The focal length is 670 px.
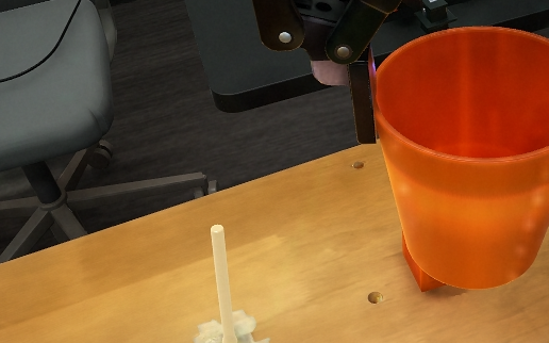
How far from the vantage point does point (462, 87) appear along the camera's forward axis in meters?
0.272

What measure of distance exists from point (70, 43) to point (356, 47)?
3.586 ft

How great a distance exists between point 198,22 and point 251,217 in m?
0.244

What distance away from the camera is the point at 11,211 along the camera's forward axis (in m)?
1.530

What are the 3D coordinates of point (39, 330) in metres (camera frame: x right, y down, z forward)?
(-0.161, 0.109, 0.469)

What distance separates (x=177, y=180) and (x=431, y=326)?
1187 millimetres

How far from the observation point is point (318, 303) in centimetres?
44.4

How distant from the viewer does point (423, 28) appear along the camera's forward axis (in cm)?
55.2

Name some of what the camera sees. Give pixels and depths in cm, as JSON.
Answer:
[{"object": "orange cup", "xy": [492, 130], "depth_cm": 28.0}, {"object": "stick", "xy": [228, 317], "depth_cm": 41.2}]

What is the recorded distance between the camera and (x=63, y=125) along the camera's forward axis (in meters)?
1.071

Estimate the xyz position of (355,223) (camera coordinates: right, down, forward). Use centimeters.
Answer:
(6.0, 3.8, 49.1)

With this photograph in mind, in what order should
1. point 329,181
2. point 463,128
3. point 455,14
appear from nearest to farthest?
point 463,128, point 329,181, point 455,14

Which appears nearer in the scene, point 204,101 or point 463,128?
point 463,128

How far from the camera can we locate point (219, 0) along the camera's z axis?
0.693 meters

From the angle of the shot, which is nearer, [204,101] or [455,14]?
[455,14]

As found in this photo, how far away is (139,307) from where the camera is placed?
469 mm

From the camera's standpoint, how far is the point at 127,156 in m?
1.844

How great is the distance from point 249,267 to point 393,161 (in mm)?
260
